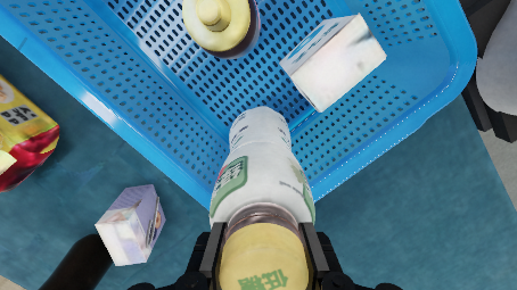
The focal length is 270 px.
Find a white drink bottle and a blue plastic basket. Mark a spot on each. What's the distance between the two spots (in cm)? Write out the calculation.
White drink bottle: at (259, 187), depth ≈ 14.4 cm
Blue plastic basket: at (431, 74), depth ≈ 24.3 cm
Difference across the image ≈ 18.0 cm
Depth difference = 24.3 - 14.4 = 9.9 cm
Straight-line distance = sqrt(difference across the image^2 + depth difference^2) = sqrt(18.0^2 + 9.9^2) = 20.5 cm
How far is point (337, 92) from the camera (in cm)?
22.2
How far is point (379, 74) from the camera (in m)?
0.298
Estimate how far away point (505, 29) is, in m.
0.273
